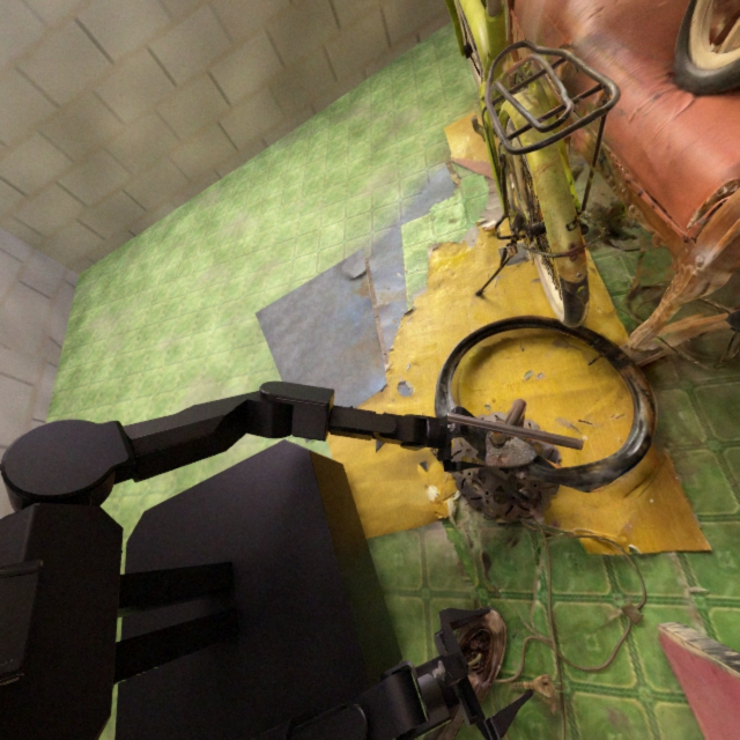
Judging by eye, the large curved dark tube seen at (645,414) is 75.1 centimetres from the camera.
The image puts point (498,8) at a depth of 63.8 centimetres.
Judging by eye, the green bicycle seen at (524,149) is 48.5 centimetres from the camera.
